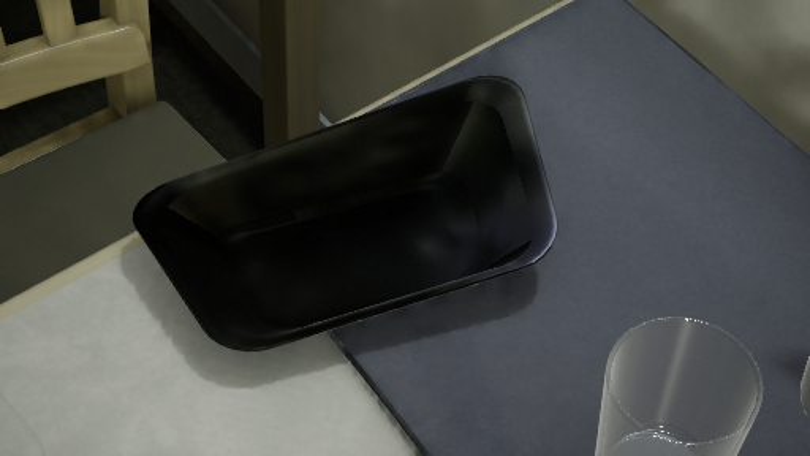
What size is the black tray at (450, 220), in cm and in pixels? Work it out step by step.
Physical span ~ 22.1 cm
Edges: (172, 284), (540, 158)
Apparent span = sqrt((540 - 172)**2 + (284 - 158)**2) = 389 px
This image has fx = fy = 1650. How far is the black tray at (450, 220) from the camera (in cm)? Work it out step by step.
Distance = focal length * physical span / apparent span = 1650 * 22.1 / 389 = 93.7 cm
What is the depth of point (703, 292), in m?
0.952
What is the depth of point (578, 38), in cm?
108.2
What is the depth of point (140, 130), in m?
1.409
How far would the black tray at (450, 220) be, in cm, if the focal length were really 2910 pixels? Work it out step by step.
Distance = focal length * physical span / apparent span = 2910 * 22.1 / 389 = 165.3 cm
